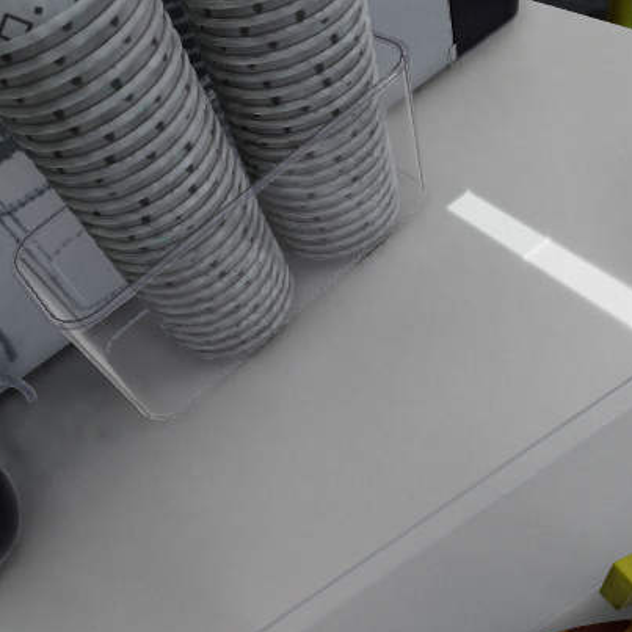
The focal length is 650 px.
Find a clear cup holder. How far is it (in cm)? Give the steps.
Location: (322, 221)
Edges: (78, 346), (410, 57)
Apparent span = sqrt((410 - 78)**2 + (346 - 57)**2) = 440 px
Real span ~ 23.1 cm
Depth = focal length * real span / apparent span = 650 * 23.1 / 440 = 34.1 cm
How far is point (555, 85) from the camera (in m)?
0.45
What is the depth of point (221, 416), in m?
0.38
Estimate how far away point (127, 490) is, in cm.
37.5
